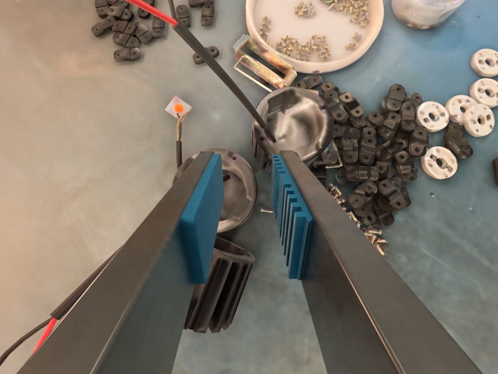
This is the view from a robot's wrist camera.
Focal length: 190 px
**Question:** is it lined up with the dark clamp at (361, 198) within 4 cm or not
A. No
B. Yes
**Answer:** A. No

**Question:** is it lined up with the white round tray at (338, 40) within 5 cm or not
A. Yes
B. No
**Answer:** B. No

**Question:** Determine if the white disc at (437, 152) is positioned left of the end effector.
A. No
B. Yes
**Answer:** A. No

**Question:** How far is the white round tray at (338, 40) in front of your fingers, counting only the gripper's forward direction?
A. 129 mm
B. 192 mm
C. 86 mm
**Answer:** A. 129 mm

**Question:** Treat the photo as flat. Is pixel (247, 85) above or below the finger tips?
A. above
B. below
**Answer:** A. above

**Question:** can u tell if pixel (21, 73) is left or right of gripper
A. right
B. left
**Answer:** B. left

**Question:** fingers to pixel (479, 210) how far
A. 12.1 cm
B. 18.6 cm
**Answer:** B. 18.6 cm

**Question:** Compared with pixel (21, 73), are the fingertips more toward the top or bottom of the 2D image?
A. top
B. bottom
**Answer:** B. bottom

